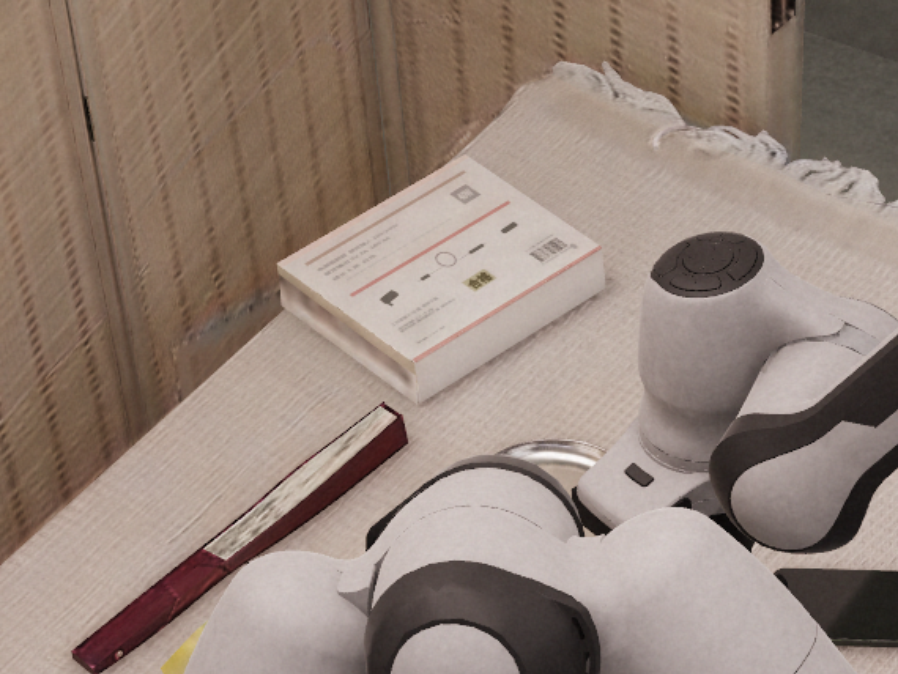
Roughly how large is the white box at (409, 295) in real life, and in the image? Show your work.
Actual size ≈ 21.3 cm
Edge pixels: (333, 343), (548, 209)
Size in pixels = √((548 − 333)² + (343 − 209)²) = 253 px
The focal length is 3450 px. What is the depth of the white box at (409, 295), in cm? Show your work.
Distance = focal length × actual size ÷ size in pixels = 3450 × 21.3 ÷ 253 = 290.5 cm
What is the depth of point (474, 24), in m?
3.20
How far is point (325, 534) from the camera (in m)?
2.64
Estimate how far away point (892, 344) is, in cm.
201.0
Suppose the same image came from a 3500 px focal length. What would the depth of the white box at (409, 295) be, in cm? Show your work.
Distance = focal length × actual size ÷ size in pixels = 3500 × 21.3 ÷ 253 = 294.7 cm
